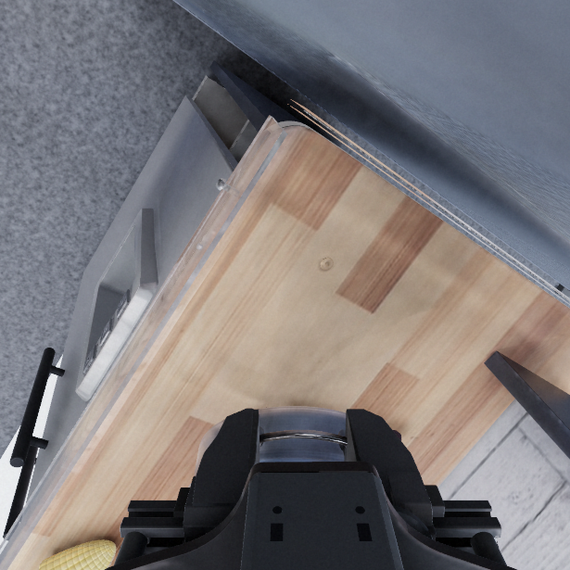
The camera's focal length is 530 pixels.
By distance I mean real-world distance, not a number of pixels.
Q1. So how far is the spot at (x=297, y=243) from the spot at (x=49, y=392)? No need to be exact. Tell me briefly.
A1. Roughly 70 cm in a straight line.

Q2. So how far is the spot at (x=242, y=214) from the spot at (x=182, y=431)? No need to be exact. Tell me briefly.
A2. Roughly 14 cm in a straight line.

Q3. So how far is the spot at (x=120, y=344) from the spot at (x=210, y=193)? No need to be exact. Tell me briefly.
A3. Roughly 13 cm in a straight line.

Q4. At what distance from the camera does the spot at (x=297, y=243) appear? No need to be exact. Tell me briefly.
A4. 28 cm.

